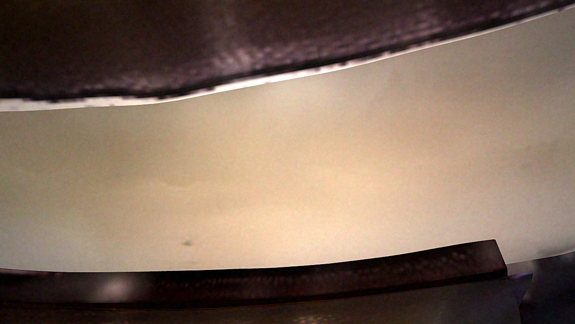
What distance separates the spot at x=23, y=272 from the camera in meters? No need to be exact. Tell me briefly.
Around 0.24 metres.
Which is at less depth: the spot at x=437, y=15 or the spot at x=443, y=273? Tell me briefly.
Going with the spot at x=437, y=15.
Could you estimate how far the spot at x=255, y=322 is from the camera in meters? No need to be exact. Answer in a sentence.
That's 0.24 metres.
